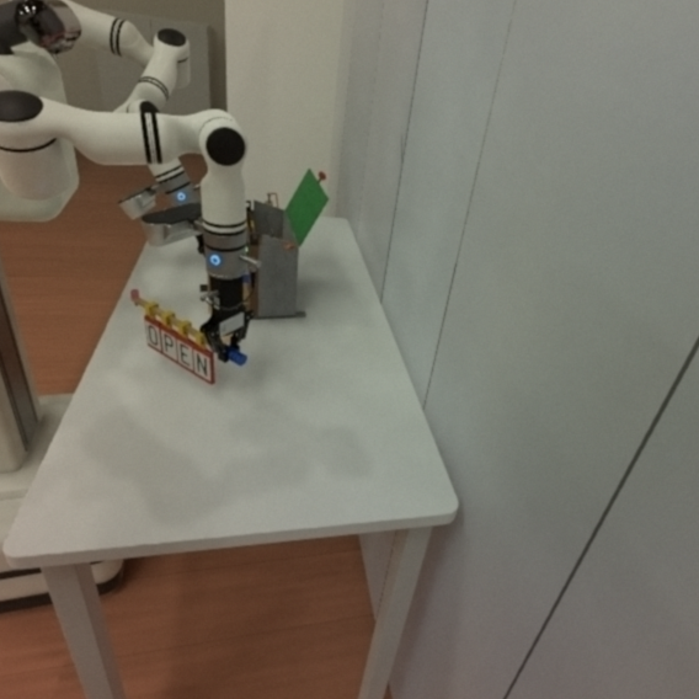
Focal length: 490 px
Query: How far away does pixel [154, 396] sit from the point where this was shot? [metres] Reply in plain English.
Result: From where the picture was taken, pixel [154, 396] is about 0.896 meters away.
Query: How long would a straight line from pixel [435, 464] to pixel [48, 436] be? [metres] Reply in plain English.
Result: The direct distance between pixel [435, 464] and pixel [48, 436] works out to 1.029 meters.
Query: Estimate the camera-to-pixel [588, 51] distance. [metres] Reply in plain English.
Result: Pixel [588, 51] has a depth from the camera of 0.438 meters.
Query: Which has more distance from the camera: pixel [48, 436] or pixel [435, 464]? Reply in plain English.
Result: From the camera's viewpoint, the farther of pixel [435, 464] and pixel [48, 436] is pixel [48, 436].
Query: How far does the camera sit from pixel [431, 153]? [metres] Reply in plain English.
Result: The z-distance from the camera to pixel [431, 153] is 0.855 meters.
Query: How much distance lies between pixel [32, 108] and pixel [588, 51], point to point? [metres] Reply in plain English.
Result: Going straight from pixel [32, 108] to pixel [588, 51] covers 0.568 meters.
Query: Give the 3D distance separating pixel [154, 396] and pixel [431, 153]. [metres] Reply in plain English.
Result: The segment joining pixel [154, 396] and pixel [431, 153] has a length of 0.650 meters.
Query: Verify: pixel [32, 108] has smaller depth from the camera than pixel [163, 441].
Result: yes
